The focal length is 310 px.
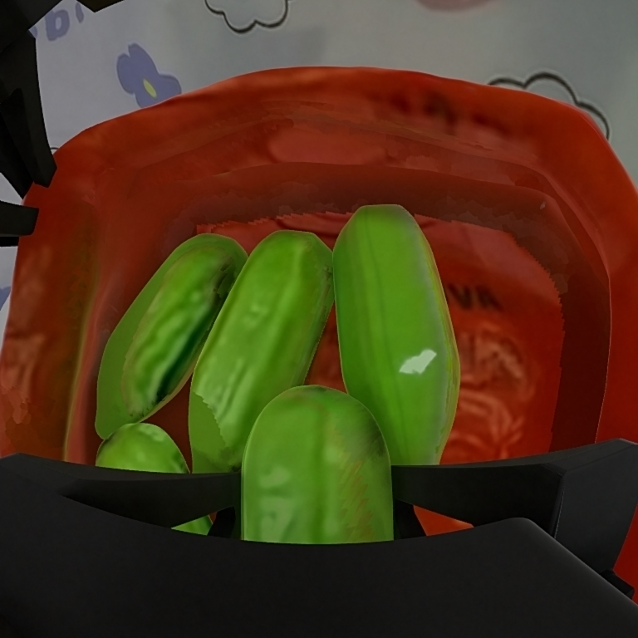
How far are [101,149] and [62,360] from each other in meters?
0.083

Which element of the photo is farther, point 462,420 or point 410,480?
point 462,420

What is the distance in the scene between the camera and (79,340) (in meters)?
0.091

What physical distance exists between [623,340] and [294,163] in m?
0.161

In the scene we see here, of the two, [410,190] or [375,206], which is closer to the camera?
[375,206]

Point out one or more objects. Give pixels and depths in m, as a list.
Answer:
- green elongated vegetable (417, 422): 0.094 m

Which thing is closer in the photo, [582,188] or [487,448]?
[582,188]

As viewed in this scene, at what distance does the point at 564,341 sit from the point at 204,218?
0.738ft

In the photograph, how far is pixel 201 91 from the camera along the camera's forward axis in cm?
8.2

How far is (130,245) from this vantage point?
145 millimetres

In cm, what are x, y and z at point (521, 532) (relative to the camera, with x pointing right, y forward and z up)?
(1.8, 1.9, -1.9)

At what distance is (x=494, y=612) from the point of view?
0.011 m

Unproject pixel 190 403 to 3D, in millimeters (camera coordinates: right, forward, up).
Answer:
(-49, 110, -32)

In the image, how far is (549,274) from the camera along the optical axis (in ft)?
0.428

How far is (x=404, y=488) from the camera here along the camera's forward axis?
2.79 inches

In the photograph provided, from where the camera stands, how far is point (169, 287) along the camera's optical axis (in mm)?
134

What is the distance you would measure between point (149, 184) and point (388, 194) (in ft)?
0.411

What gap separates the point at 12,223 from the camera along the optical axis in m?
0.063
